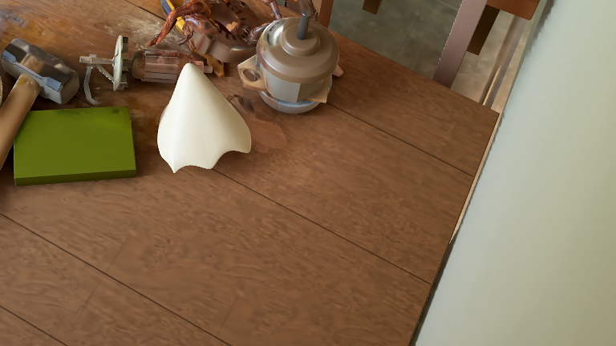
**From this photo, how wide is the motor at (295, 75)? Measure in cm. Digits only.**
12.4

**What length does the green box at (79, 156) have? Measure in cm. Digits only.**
15.0

